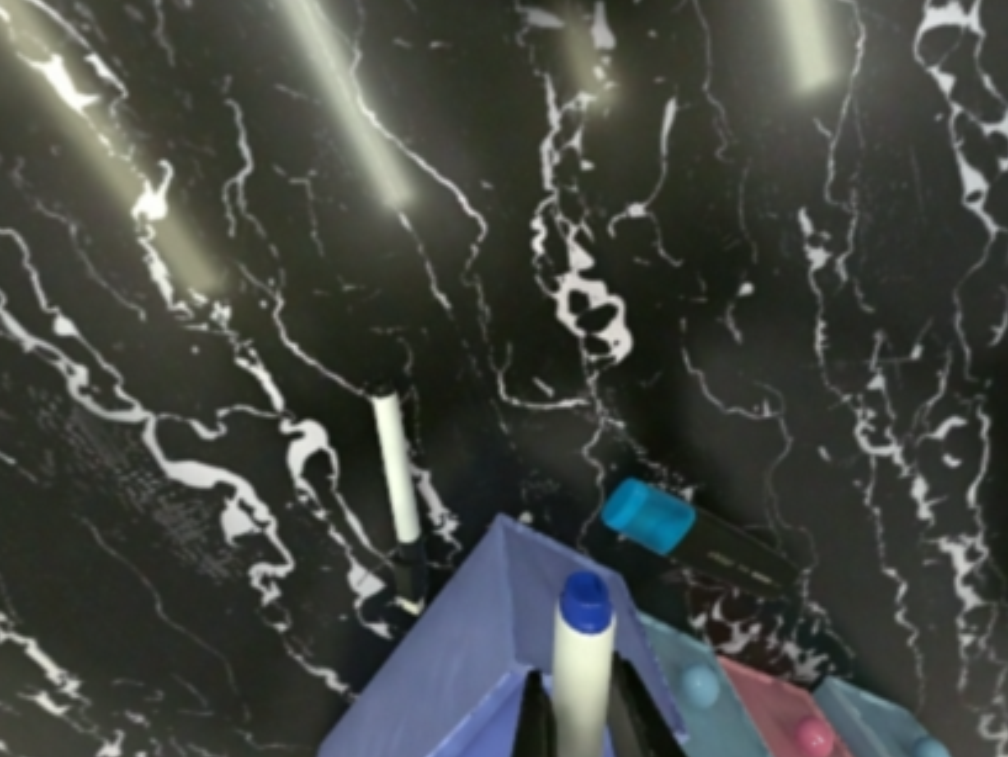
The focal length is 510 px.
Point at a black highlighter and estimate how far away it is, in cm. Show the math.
Pixel: (715, 553)
Opposite edges: (724, 581), (747, 535)
Span in pixels = sqrt((747 - 724)^2 + (581 - 535)^2) = 51 px
True span ≈ 2.5 cm
Distance = focal length * true span / span in pixels = 510 * 2.5 / 51 = 25.0 cm
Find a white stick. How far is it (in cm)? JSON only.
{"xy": [402, 474], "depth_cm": 20.7}
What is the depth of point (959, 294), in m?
0.220
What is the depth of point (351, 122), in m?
0.171
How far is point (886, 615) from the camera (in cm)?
28.4
